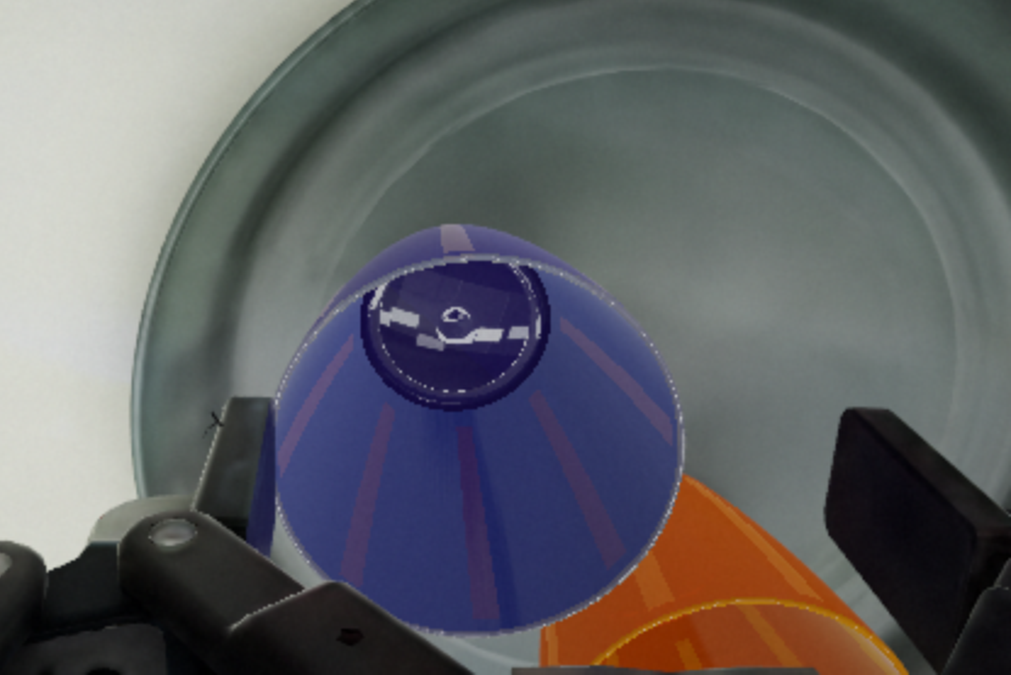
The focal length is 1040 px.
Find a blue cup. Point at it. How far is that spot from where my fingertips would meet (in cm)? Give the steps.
Where the fingertips would meet: at (539, 421), depth: about 17.2 cm
Blue cup: at (442, 410), depth: about 27.2 cm
Ahead = object depth - fingertip depth = 27.2 - 17.2 = 10.0 cm
Right of the fingertips: about -1.1 cm
Down from the fingertips: about 1.0 cm
Straight-line distance = sqrt(ahead^2 + right^2 + down^2) = sqrt(10.0^2 + (-1.1)^2 + 1.0^2) = 10.1 cm
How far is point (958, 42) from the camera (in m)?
0.23
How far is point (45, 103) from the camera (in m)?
0.26
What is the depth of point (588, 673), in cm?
9.8
